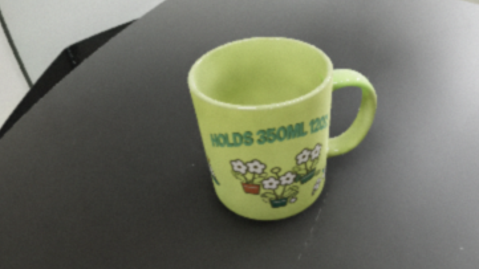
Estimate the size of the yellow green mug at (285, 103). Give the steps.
Real span ≈ 11.8 cm
Opposite edges: (268, 37), (311, 204)
Span in pixels = √((311 − 268)² + (204 − 37)²) = 172 px
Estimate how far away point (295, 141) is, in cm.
19.5
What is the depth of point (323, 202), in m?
0.253
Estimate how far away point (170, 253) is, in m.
0.233
